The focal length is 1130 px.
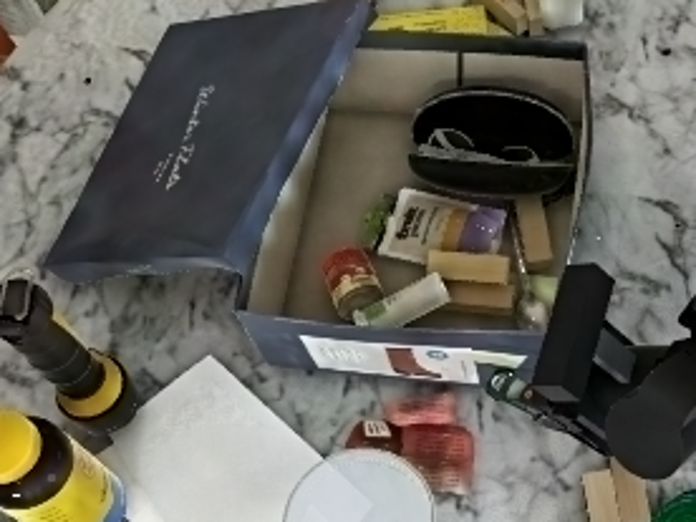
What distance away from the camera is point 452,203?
3.635 feet

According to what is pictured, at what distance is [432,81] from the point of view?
3.759ft

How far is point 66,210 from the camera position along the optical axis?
1215mm

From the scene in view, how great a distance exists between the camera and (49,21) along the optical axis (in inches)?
53.62

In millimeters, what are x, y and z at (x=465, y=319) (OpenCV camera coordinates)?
(110, 54, 1056)

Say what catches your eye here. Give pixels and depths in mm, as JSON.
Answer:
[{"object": "white sheet", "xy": [190, 475], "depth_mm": 1023}, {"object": "black case", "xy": [508, 112], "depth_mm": 1144}]

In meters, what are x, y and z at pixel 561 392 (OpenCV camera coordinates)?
(0.138, 0.084, 0.721)

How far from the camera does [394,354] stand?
0.983 metres

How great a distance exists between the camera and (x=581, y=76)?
3.575 ft

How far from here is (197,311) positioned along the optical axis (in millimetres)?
1121

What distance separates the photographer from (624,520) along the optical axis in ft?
2.995

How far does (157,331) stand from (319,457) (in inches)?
8.56

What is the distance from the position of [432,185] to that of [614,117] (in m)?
0.202

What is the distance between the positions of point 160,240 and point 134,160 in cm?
15.4
